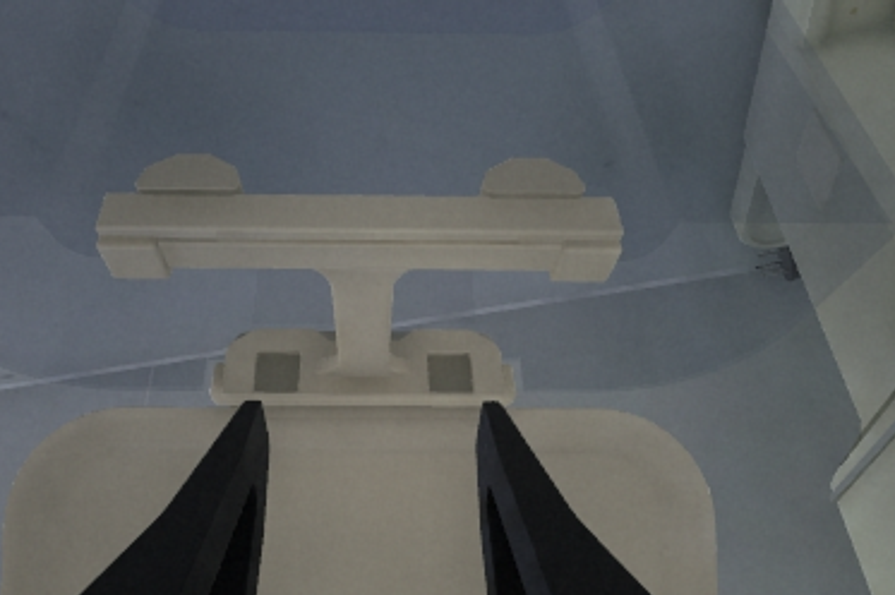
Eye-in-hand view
Input: what's the forward distance to the point at 797,397 from the fingertips along the approach axis
Output: About 20.8 cm
Input: how far do I still have to push forward to be even with the point at 613,509
Output: About 1.3 cm
Input: does the tool need to go right to center on the point at 613,509
Reply YES or NO.
Output: YES
Input: Is the point at 797,397 left or right of the robot hand?
Output: Right
